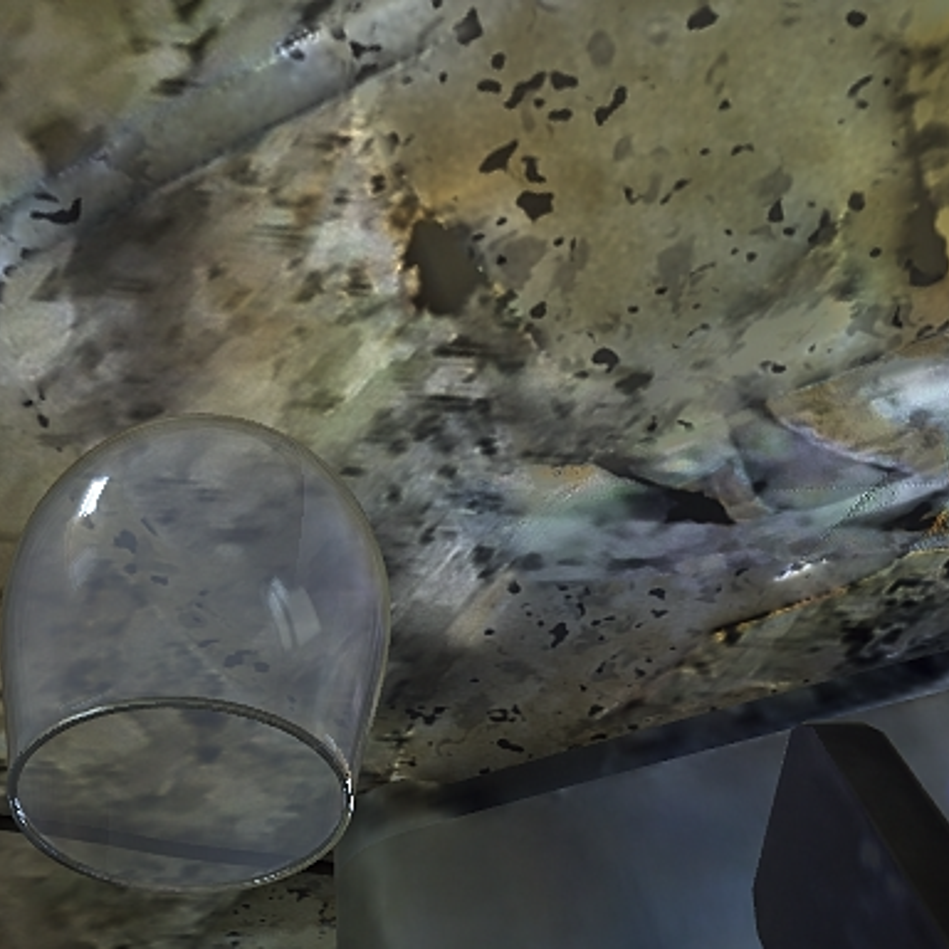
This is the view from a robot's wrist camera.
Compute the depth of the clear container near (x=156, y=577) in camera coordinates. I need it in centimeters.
About 20.2 centimeters.
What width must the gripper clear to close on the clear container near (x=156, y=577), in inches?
3.1 inches, roughly.
